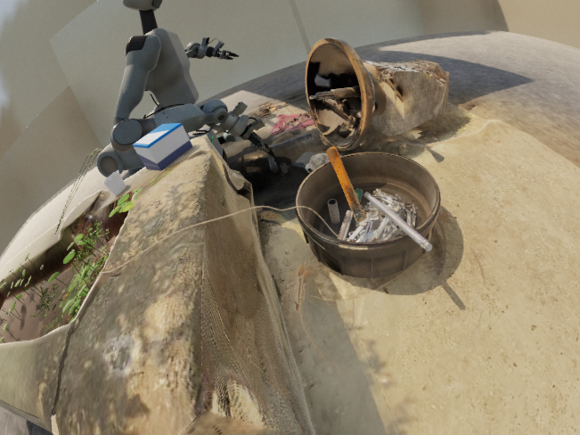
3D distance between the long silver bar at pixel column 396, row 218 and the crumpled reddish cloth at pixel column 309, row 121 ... 116 centimetres
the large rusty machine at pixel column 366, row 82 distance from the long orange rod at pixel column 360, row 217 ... 49 centimetres
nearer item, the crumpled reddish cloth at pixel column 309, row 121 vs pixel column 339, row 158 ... pixel column 339, row 158
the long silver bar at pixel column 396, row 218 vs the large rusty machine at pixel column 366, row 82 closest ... the long silver bar
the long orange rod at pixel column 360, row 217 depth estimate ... 67 centimetres
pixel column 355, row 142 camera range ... 96 centimetres
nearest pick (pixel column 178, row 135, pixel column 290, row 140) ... pixel column 178, row 135
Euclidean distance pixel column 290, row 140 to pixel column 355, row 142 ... 49 centimetres
